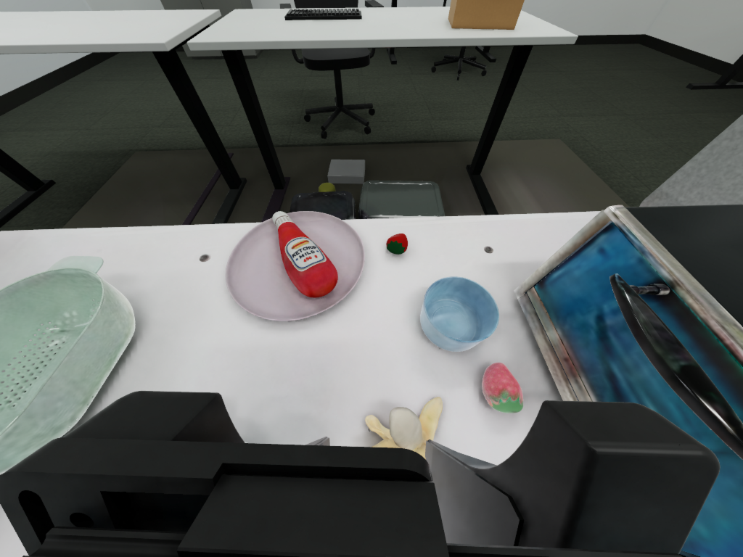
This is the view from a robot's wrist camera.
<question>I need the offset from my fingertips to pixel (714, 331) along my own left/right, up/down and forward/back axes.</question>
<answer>Right: 0.275m, then up: 0.037m, then forward: 0.078m</answer>
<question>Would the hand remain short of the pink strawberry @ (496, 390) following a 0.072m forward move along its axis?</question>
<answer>Yep</answer>
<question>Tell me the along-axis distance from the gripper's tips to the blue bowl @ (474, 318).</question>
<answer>0.277m</answer>
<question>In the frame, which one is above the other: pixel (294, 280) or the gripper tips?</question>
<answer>Pixel (294, 280)</answer>
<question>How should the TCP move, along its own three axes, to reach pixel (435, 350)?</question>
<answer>Right: 0.093m, then down: 0.083m, then forward: 0.237m</answer>
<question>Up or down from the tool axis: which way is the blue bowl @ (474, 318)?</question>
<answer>Down</answer>
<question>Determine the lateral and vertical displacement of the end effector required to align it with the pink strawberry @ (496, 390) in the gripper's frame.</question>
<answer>Right: 0.157m, then down: 0.095m</answer>
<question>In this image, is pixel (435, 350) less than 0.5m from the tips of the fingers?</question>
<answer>Yep</answer>
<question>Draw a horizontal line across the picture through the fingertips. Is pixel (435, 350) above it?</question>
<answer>Yep</answer>
